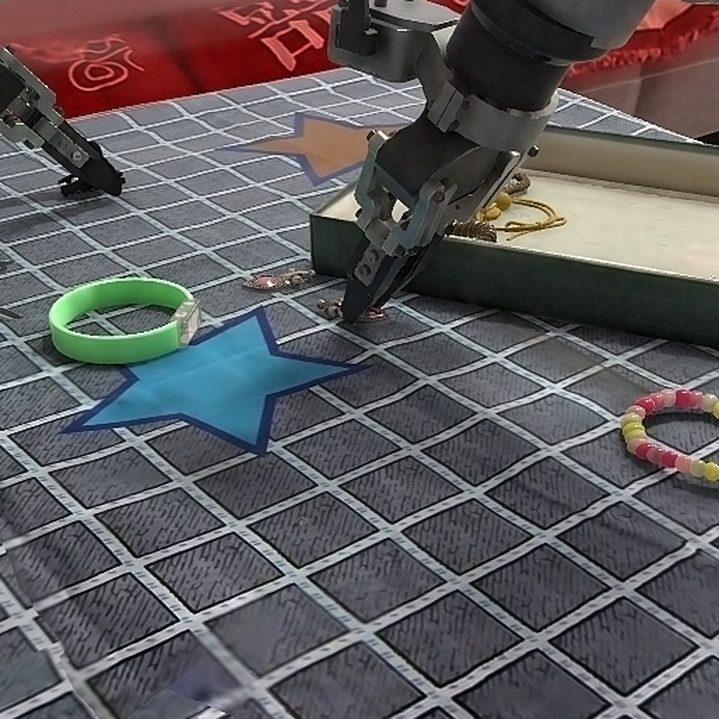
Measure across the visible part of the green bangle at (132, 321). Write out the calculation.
True size ≈ 7.2 cm
Endpoints: (48, 321), (202, 321)
Apparent size = 202 - 48 = 154 px
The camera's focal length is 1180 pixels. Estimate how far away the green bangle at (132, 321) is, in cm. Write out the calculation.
Distance = focal length * true size / apparent size = 1180 * 7.2 / 154 = 55.2 cm
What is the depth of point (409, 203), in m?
0.51
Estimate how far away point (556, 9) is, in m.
0.44
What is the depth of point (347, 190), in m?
0.67
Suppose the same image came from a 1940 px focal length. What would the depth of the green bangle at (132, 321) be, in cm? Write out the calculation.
Distance = focal length * true size / apparent size = 1940 * 7.2 / 154 = 90.7 cm
